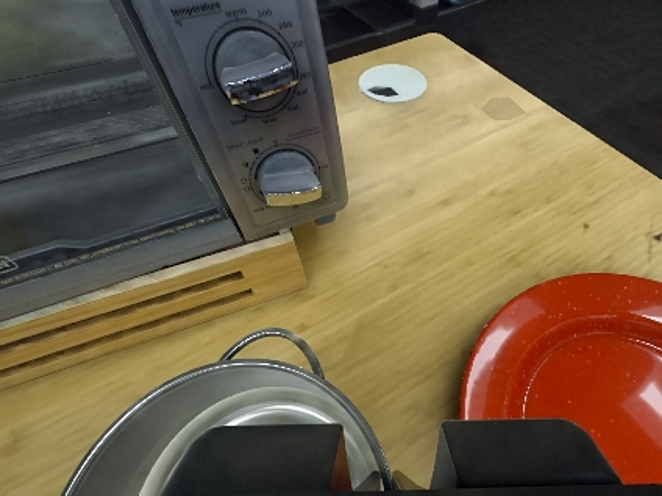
Q: Along the viewing direction, how far away is the wooden slotted stand at (77, 329)?
A: 28.0 cm
Q: Under 62 cm from the camera, the spot at pixel (280, 297)? Return a boolean.
A: True
Q: quick check: the spot at pixel (615, 425) or the spot at pixel (452, 95) closer to cam?
A: The spot at pixel (615, 425)
Q: What's the distance to the spot at pixel (58, 487) from the camera position?
A: 25.4 cm
